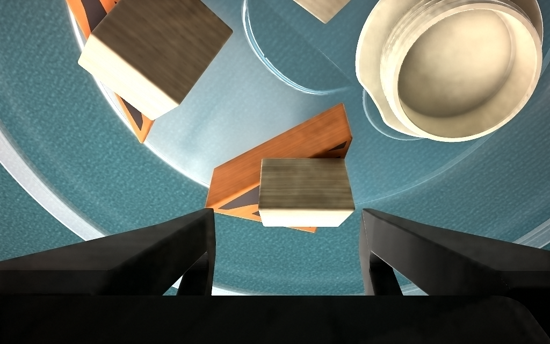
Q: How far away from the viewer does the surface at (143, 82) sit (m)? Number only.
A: 0.125
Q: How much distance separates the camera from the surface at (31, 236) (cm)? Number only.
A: 22.0
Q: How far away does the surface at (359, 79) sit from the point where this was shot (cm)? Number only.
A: 16.9
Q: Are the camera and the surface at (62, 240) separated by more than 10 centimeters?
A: Yes.
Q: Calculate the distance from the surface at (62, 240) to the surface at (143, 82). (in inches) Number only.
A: 5.0
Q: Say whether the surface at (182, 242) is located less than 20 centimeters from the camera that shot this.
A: Yes.
